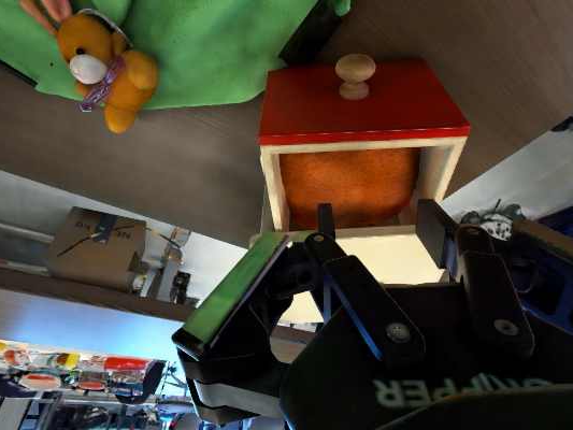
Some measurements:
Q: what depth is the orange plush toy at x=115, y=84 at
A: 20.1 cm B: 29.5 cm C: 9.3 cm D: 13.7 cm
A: A
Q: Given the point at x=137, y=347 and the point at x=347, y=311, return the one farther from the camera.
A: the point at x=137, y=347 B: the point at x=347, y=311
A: A
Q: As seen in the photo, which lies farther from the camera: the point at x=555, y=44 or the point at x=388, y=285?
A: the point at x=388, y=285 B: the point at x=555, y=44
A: B
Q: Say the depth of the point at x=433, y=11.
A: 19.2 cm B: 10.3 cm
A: A
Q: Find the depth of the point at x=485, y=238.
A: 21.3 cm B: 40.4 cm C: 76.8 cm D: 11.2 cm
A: D
